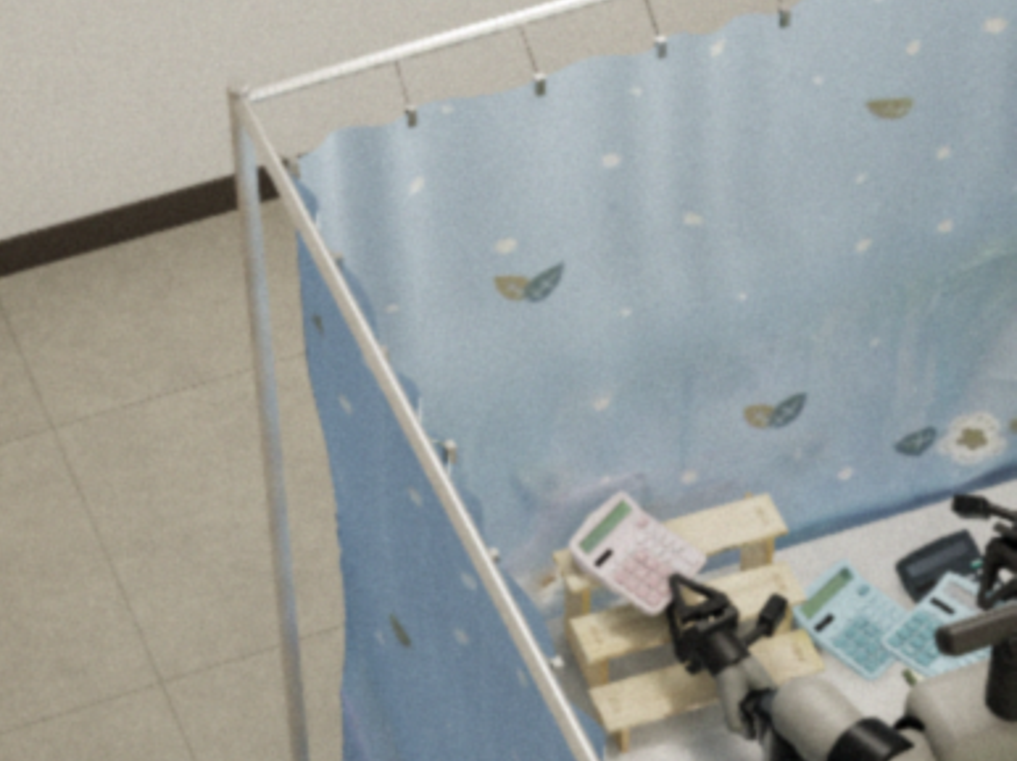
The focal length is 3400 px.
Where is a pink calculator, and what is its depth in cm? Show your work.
Location: (641, 554)
Endpoints: (587, 519), (668, 582)
Apparent span = sqrt((668 - 587)^2 + (582 - 519)^2) = 103 px
Actual span: about 13.1 cm
Depth = focal length * actual span / apparent span = 3400 * 13.1 / 103 = 432.4 cm
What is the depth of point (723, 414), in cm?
438.7
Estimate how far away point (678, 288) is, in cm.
419.3
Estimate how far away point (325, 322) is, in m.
3.804
